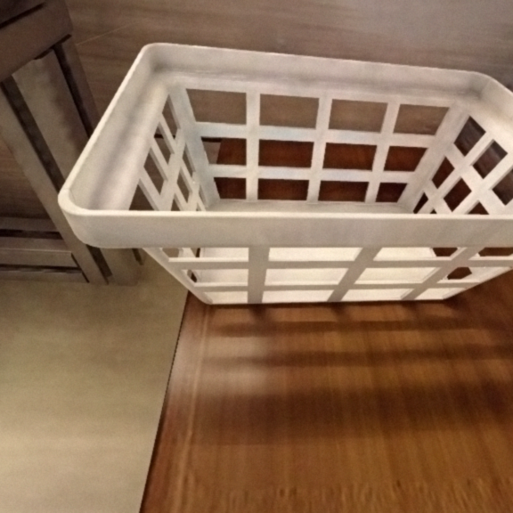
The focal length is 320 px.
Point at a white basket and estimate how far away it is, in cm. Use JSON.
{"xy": [296, 258], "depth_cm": 9.6}
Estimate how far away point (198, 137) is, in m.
0.145
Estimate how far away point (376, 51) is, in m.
0.195
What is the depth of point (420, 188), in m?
0.169
